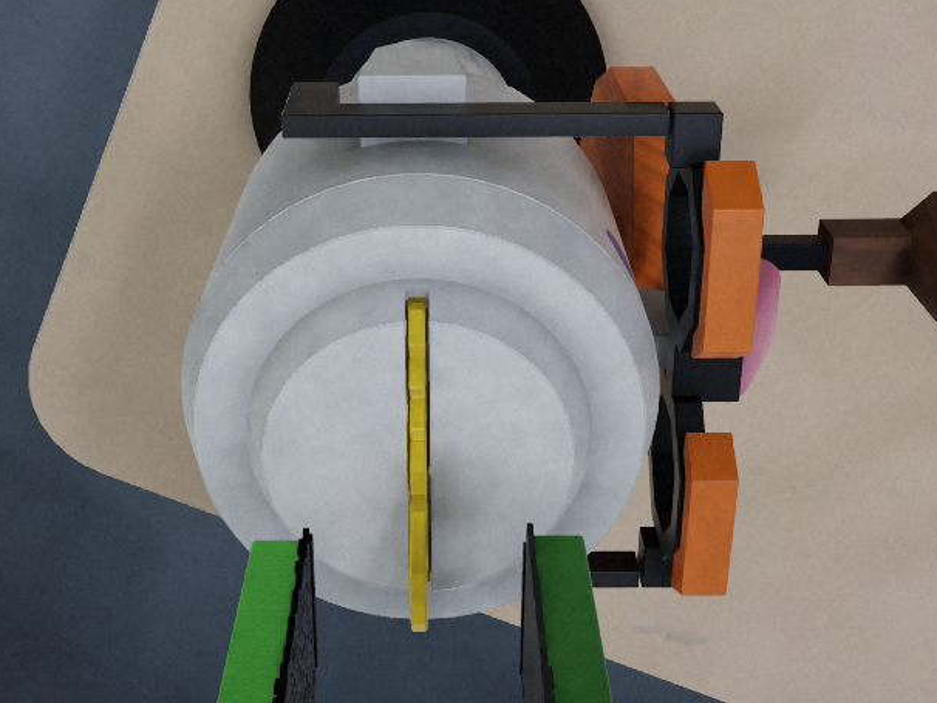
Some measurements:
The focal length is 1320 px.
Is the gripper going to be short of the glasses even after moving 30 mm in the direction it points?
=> Yes
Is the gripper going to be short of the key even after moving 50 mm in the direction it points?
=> No
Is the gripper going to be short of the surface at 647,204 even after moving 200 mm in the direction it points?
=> No
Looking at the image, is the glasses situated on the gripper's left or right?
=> right
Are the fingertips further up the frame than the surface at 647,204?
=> No
